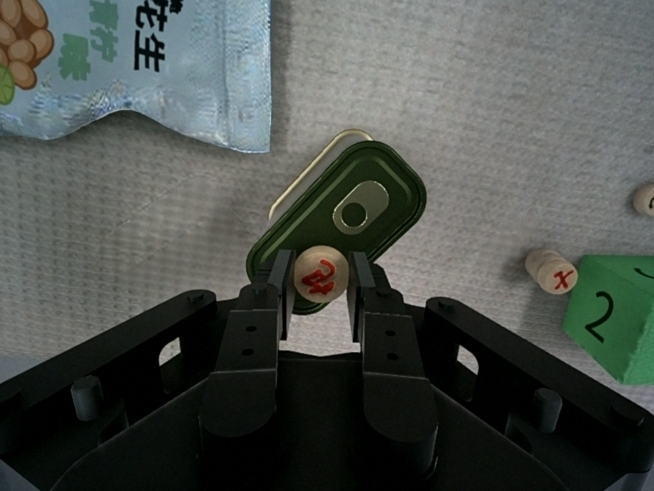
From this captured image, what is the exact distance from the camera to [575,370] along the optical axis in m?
0.084

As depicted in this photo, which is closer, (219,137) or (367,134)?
(219,137)

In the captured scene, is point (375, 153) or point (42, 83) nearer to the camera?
point (375, 153)

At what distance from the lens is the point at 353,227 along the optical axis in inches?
7.02

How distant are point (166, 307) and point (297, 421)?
56 mm

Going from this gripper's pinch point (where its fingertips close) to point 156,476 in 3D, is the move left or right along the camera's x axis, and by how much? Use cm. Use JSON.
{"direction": "left", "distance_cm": 2.4}

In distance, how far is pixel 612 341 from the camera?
25.3 cm

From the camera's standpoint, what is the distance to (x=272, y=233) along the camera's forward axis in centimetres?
17.8

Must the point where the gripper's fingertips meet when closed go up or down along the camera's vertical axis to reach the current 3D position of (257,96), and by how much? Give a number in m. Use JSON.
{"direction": "up", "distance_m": 0.099}

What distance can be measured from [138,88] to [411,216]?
155mm

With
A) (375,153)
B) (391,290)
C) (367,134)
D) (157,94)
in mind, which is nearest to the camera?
(391,290)

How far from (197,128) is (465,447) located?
203 millimetres

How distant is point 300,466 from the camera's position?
0.059 m

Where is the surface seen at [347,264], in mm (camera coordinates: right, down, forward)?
(9, 8, 156)

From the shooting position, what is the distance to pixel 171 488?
55 mm

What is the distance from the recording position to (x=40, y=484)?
2.43 inches

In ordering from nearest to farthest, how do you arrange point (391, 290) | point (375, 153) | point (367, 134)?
1. point (391, 290)
2. point (375, 153)
3. point (367, 134)

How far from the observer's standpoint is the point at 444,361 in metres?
0.110

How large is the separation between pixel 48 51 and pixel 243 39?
108 millimetres

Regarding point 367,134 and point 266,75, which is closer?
point 266,75

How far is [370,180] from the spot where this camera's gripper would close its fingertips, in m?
0.052

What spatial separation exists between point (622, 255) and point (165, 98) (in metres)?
0.338

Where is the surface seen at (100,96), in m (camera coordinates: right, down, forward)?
(-0.121, -0.080, 0.197)

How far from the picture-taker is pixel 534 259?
27.4 centimetres

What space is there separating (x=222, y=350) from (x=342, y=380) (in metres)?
0.026

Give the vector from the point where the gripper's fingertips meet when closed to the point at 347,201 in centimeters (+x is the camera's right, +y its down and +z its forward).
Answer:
(1.2, -3.4, 1.9)

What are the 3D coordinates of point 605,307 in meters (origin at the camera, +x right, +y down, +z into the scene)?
(0.197, 0.044, 0.260)
